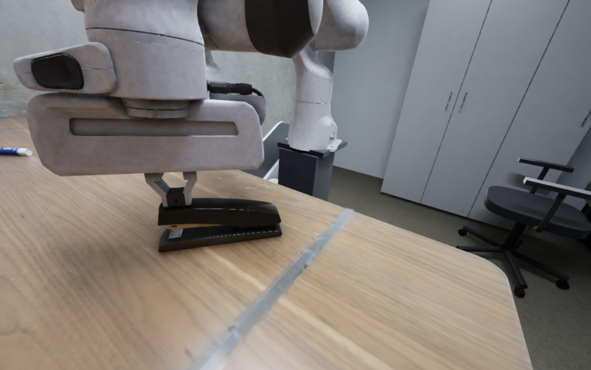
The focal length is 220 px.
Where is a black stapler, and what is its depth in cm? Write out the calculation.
Position in the image: (261, 218)
Edges: (168, 226), (278, 211)
Span in the image = sqrt((278 - 168)^2 + (226 - 211)^2) = 111 px
Physical span ≈ 13.7 cm
Distance from the camera = focal length * physical span / span in the image = 220 * 13.7 / 111 = 27.2 cm
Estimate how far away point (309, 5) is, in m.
0.204
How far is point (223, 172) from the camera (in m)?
0.510
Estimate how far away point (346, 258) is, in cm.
28.6
